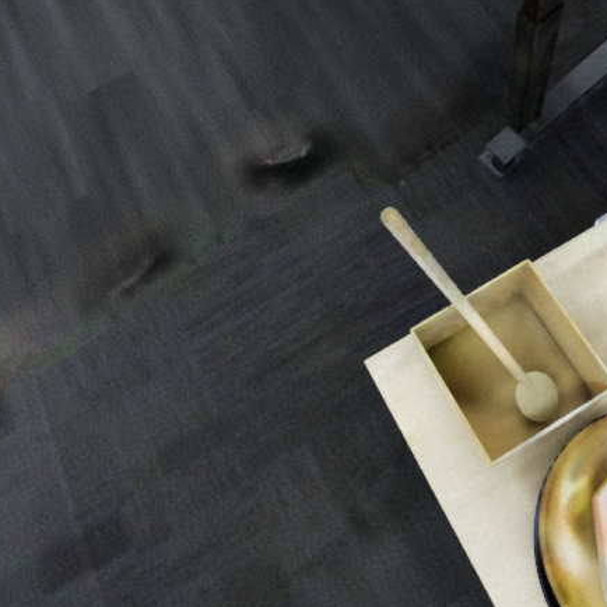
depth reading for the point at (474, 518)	0.6 m.
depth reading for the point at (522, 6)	1.1 m.
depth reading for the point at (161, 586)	1.6 m.
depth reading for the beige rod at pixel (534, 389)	0.6 m.
